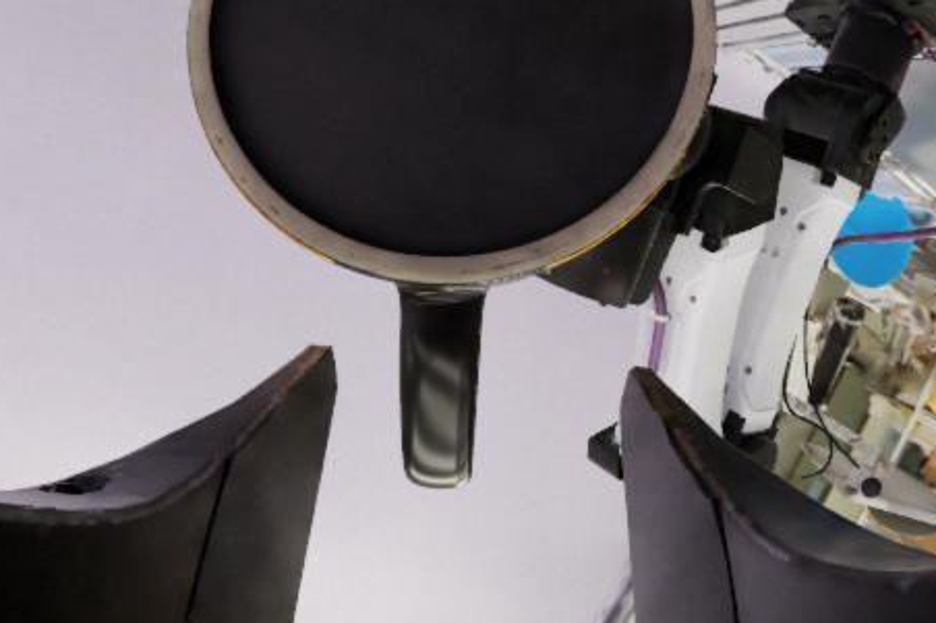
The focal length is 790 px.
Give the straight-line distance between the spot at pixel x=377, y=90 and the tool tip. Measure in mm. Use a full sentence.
Measured at the fingertips, my distance to the spot at pixel x=377, y=90 is 52 millimetres.
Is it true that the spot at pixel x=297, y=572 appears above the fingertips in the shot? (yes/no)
No.
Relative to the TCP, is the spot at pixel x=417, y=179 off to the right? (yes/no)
no
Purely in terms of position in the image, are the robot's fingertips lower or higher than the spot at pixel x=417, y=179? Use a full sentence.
The robot's fingertips are lower in the image.
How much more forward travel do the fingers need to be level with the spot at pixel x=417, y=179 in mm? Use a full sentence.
Only counting the approach direction, the spot at pixel x=417, y=179 is forward of the fingertip plane by 24 millimetres.
